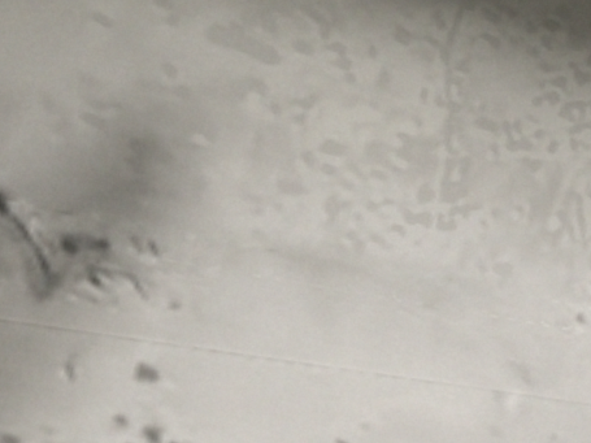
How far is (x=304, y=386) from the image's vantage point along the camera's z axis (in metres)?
0.754

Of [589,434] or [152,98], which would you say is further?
[589,434]

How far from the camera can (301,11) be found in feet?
2.389

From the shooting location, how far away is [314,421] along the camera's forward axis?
29.88 inches

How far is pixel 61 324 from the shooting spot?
2.307ft

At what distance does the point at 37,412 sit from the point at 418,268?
0.273 m

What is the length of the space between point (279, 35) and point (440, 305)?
0.221 metres

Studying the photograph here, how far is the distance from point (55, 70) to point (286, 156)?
0.514 feet

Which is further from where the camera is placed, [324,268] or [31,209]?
[324,268]

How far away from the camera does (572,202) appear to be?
2.628 ft

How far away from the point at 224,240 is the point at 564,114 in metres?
0.267

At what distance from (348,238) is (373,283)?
0.037 meters

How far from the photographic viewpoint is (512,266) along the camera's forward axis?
79.2 centimetres

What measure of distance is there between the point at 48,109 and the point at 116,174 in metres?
0.057

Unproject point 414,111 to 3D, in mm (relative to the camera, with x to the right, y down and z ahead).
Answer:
(83, -76, 758)

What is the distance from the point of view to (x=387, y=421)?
0.775 meters

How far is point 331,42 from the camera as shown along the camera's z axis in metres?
0.736

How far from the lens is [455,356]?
786mm

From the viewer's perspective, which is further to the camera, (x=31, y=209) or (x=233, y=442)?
(x=233, y=442)

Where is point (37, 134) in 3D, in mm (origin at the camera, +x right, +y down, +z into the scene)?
(-158, -53, 688)

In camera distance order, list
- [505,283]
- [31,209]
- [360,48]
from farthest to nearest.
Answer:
[505,283]
[360,48]
[31,209]

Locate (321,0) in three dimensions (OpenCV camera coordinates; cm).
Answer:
(1.7, -14.6, 73.1)

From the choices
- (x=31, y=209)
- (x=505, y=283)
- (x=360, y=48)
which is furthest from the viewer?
(x=505, y=283)
